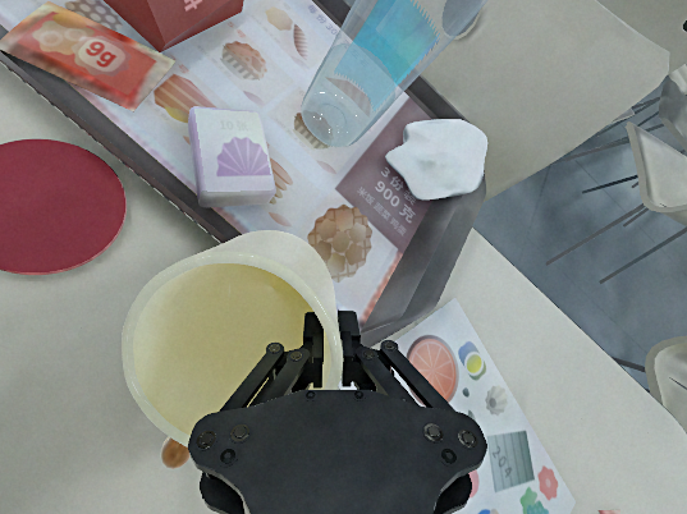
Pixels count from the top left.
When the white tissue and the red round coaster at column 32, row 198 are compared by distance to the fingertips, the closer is the red round coaster.
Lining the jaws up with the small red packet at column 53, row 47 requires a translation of 19 cm to the left and 12 cm up.
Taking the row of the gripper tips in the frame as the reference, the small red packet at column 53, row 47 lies above it.
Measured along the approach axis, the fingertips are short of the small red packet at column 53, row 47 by 14 cm.
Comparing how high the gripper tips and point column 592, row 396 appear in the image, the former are higher.
